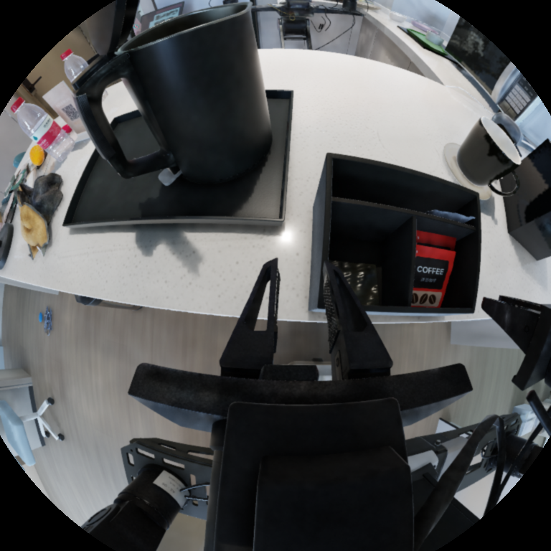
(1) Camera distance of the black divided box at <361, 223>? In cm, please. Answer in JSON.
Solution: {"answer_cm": 17.9}
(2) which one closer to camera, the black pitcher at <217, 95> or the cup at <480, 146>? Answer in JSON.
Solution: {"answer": "black pitcher"}
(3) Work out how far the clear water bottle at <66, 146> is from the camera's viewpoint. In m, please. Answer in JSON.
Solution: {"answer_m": 0.265}
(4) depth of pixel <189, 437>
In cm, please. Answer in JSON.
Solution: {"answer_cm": 92.2}
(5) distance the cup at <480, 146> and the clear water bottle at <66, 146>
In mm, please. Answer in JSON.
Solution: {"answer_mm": 760}
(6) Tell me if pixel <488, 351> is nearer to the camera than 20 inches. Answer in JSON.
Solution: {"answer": false}
